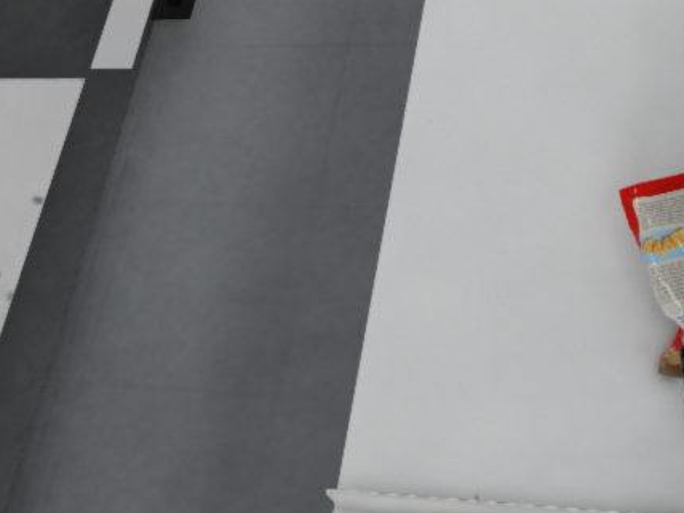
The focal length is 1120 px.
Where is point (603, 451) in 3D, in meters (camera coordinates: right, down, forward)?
(0.255, 0.190, 1.078)

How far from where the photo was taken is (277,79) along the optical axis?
2.362 meters

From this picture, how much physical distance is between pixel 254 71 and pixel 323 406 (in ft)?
2.576

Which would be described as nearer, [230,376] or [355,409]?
[355,409]

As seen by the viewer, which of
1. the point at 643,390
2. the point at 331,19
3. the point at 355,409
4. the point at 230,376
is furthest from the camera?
the point at 331,19

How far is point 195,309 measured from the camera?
215.2 cm

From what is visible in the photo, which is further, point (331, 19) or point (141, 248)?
point (331, 19)

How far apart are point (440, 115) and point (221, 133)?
109.0 centimetres

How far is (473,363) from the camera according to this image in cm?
115.5

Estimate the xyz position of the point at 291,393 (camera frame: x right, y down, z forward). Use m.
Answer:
(-0.089, 0.246, 2.018)

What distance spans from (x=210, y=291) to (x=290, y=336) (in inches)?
7.75

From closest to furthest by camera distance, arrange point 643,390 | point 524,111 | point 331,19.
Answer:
1. point 643,390
2. point 524,111
3. point 331,19

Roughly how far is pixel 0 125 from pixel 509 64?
1.510 m

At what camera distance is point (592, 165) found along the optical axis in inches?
48.27

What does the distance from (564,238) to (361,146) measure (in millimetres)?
1072

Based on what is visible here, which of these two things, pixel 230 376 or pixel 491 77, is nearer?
pixel 491 77

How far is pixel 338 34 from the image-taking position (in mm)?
2376

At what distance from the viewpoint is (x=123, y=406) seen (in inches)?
82.47

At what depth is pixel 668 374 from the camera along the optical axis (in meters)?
1.090

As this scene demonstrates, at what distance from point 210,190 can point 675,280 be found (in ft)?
4.427

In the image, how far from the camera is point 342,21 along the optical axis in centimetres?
238.9

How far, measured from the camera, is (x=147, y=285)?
86.81 inches

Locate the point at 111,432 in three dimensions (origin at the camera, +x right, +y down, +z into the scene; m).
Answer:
(-0.420, 0.320, 2.077)
